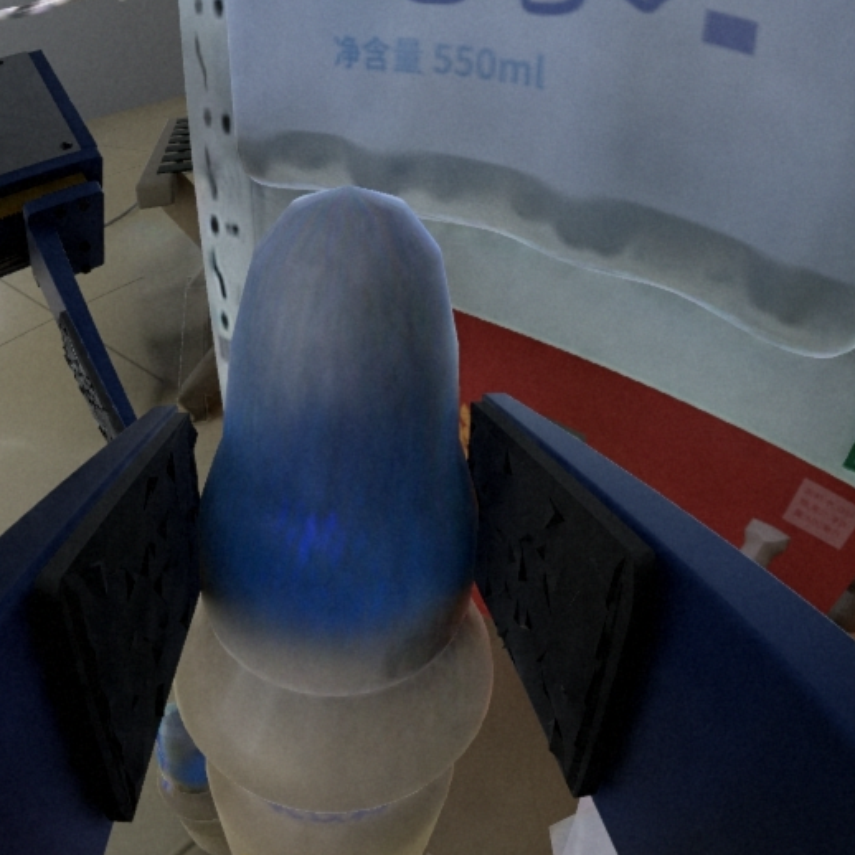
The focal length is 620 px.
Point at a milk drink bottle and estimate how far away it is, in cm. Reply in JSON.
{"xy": [363, 575], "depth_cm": 6.9}
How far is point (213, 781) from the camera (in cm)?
11.8
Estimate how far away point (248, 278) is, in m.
0.06
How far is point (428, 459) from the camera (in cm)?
6.7
